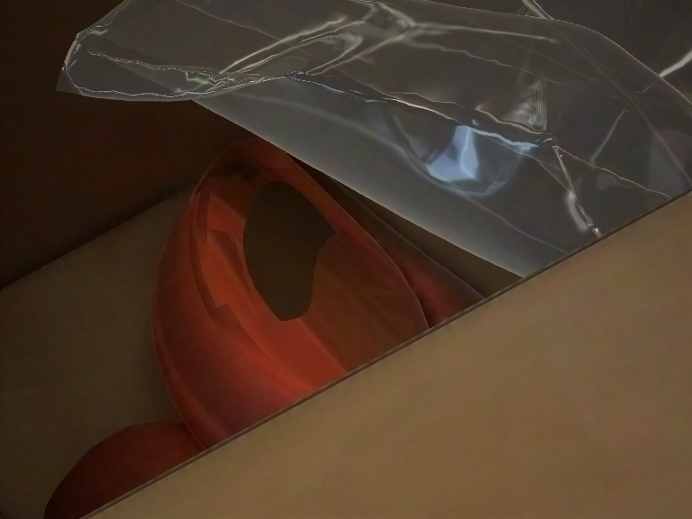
What's the distance to the point at <69, 466> from the camera position?

636 mm

From where this photo was taken, how far away is the point at <150, 411>?

641 mm

Which of the point at <477, 268> and the point at <306, 460> is the camera farther from?

The point at <477, 268>

Quick one: depth of the point at <247, 218>?

601 mm

How far into the scene is the point at <646, 351>, counting from the camera?

327 mm

Checking: how far is the point at <69, 466> from the point at <622, 423>?

347 mm

